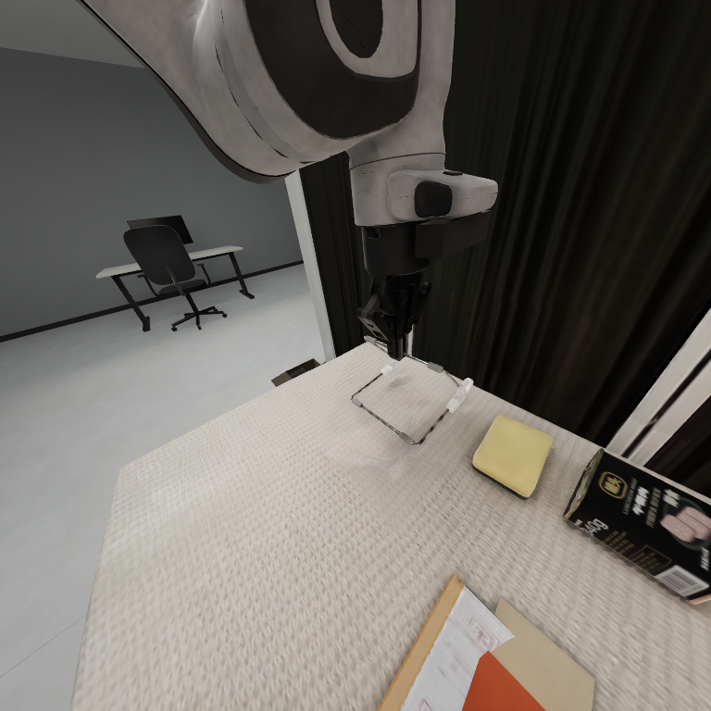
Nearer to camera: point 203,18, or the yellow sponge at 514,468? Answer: Point 203,18
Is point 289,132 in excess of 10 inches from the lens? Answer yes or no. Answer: No
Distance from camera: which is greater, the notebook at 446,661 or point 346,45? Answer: The notebook at 446,661
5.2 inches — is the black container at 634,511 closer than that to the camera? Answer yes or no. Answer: No
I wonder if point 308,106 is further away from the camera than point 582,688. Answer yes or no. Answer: No
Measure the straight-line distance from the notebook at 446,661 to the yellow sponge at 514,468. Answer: 7.5 inches
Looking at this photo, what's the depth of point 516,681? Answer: 6.9 inches
